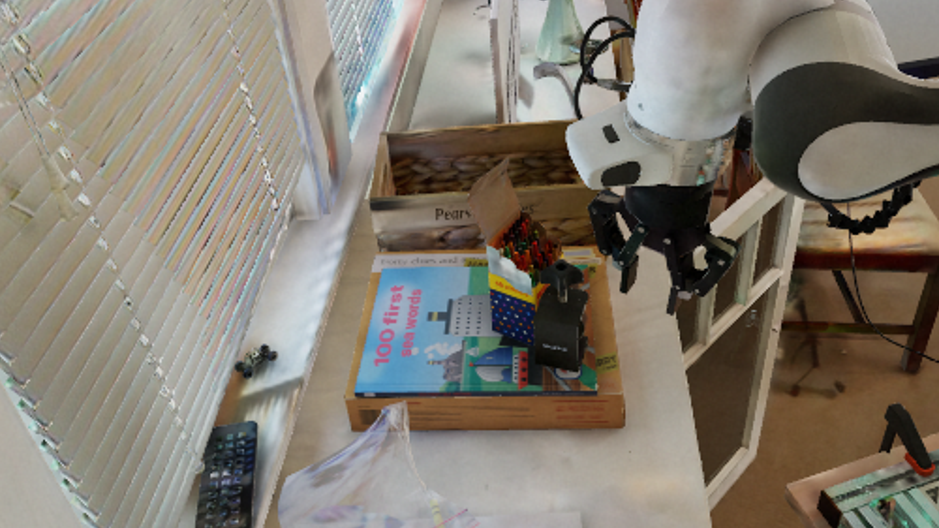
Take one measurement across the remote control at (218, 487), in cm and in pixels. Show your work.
Real span ~ 5.1 cm
Edges: (199, 486), (253, 490)
Span in the image = sqrt((253 - 199)**2 + (490 - 486)**2) = 54 px
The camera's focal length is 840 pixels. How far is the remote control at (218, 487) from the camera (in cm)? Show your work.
Distance from the camera = focal length * real span / span in the image = 840 * 5.1 / 54 = 79.3 cm
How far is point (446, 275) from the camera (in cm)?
102.5
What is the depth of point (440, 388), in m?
0.877
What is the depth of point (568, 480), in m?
0.848
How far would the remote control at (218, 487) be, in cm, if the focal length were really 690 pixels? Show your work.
Distance from the camera = focal length * real span / span in the image = 690 * 5.1 / 54 = 65.2 cm
